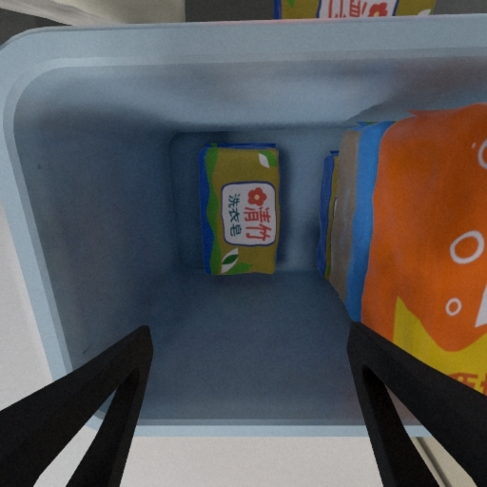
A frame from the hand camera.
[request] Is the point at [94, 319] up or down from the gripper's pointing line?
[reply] Down.
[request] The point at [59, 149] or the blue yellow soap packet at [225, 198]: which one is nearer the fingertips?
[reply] The point at [59, 149].
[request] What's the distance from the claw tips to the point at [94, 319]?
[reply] 9.3 cm.
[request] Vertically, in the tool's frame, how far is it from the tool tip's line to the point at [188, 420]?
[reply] Down by 6.5 cm.
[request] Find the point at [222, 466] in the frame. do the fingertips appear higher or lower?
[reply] Higher.
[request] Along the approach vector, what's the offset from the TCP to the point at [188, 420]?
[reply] 0.8 cm.
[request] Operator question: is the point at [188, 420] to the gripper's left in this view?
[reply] Yes.
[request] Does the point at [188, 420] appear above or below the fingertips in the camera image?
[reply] Below.
